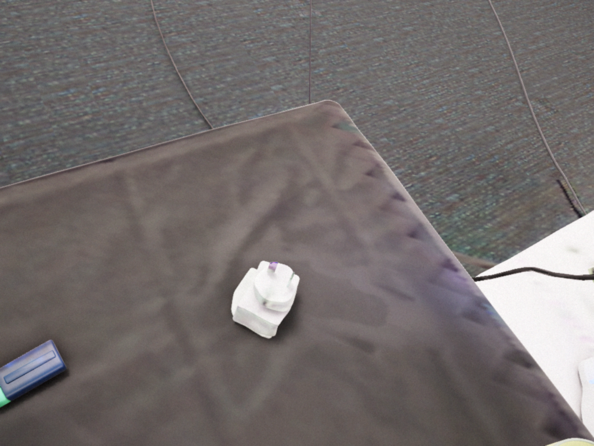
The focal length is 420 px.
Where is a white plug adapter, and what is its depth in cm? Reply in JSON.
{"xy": [263, 314], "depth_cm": 33.6}
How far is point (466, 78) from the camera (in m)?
1.569
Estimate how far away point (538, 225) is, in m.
1.251
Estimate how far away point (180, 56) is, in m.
1.330
